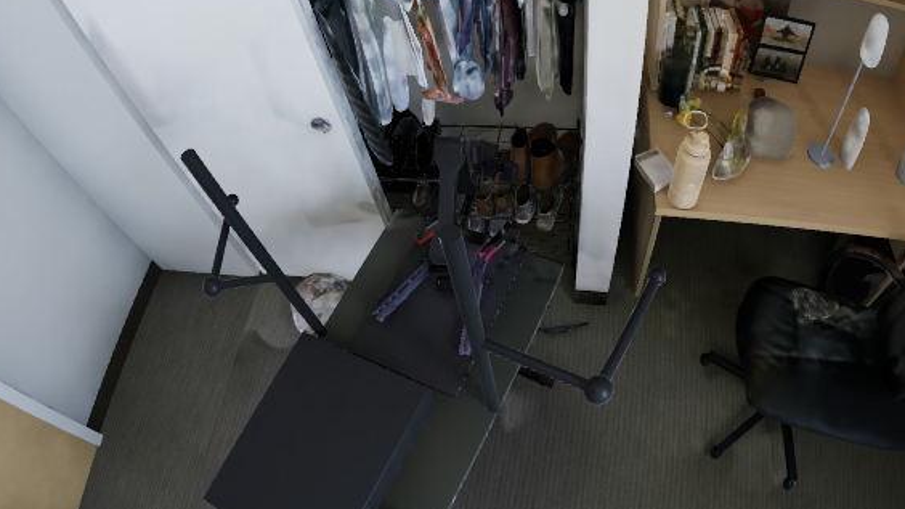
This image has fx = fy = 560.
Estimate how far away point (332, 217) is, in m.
2.082
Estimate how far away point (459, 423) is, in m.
1.313
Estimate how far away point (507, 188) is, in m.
2.133
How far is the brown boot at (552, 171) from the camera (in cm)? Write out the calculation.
Real size ≈ 17.0 cm
Opposite edges: (552, 141), (552, 191)
Size in the image = 191 − 141 = 50 px
Depth = focal length × real size ÷ size in the image = 560 × 17.0 ÷ 50 = 190.4 cm
